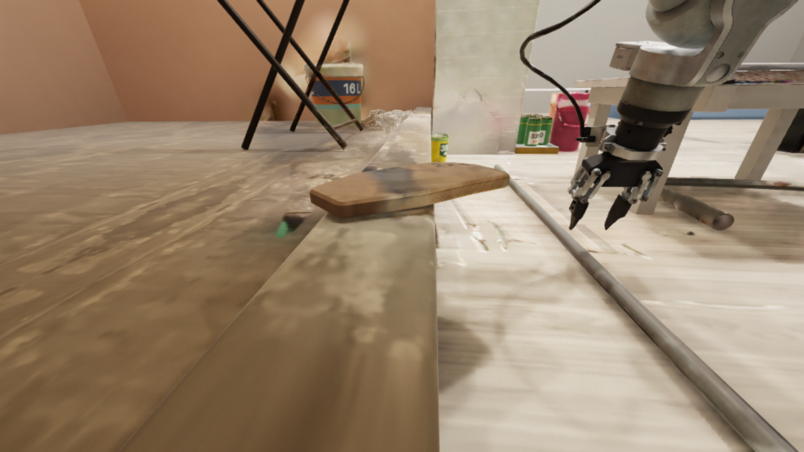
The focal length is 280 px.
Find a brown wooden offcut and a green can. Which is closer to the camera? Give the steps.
Brown wooden offcut: pixel (362, 187), depth: about 25.5 cm
Green can: pixel (532, 122), depth: about 121.5 cm
Depths: 25.5 < 121.5
Closer to the camera: brown wooden offcut
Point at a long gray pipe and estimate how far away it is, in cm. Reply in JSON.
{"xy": [691, 367], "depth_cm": 27.2}
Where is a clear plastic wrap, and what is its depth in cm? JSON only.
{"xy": [377, 118], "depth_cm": 116.3}
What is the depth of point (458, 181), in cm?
26.8
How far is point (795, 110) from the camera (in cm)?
76.1
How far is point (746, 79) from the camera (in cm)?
43.6
